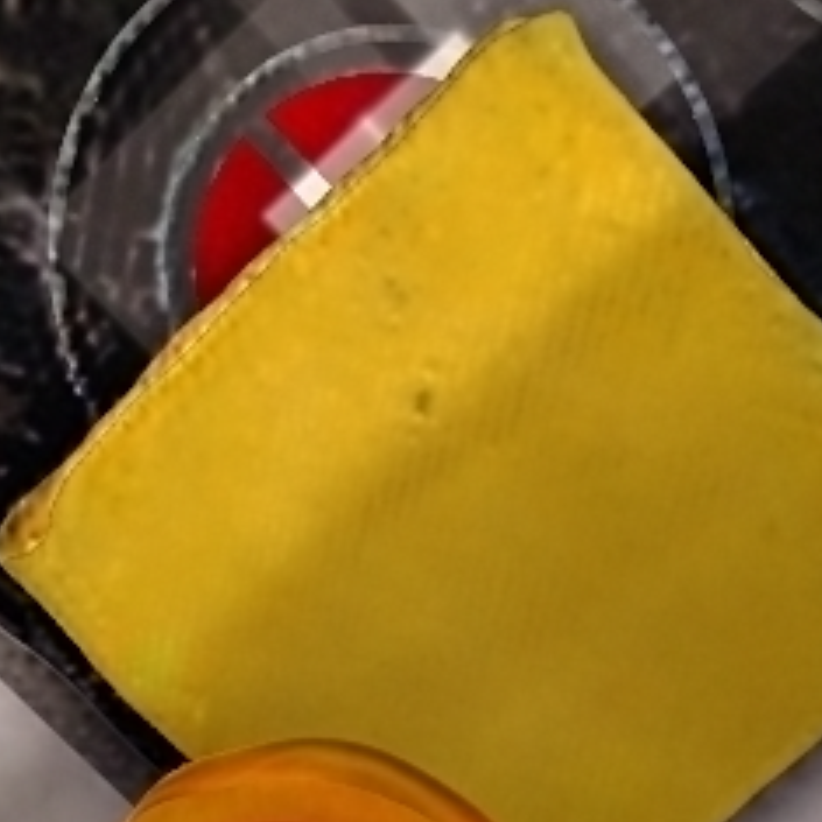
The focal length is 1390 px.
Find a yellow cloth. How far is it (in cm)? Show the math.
Pixel: (477, 407)
Endpoints: (255, 257), (741, 805)
Size in pixels = sqrt((741 - 255)^2 + (805 - 257)^2) = 732 px
Physical size ≈ 10.2 cm
Depth = focal length * physical size / size in pixels = 1390 * 10.2 / 732 = 19.4 cm
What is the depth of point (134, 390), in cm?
18.6
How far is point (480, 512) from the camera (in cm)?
18.5
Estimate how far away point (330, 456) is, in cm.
18.3
